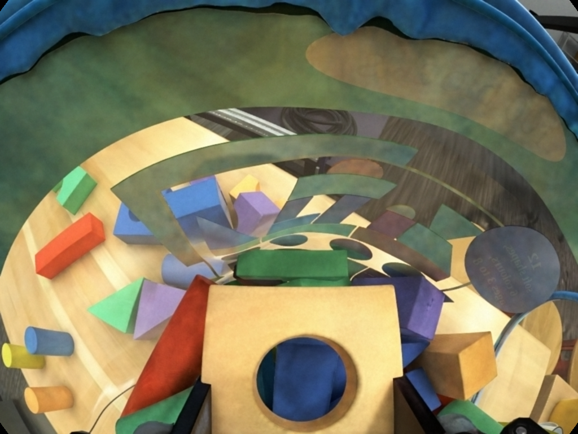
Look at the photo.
lens-to-point at (x=318, y=320) distance: 8 cm.
camera-to-tan block located at (x=266, y=319) distance: 8 cm.
estimated depth of the point at (x=241, y=260): 16 cm.
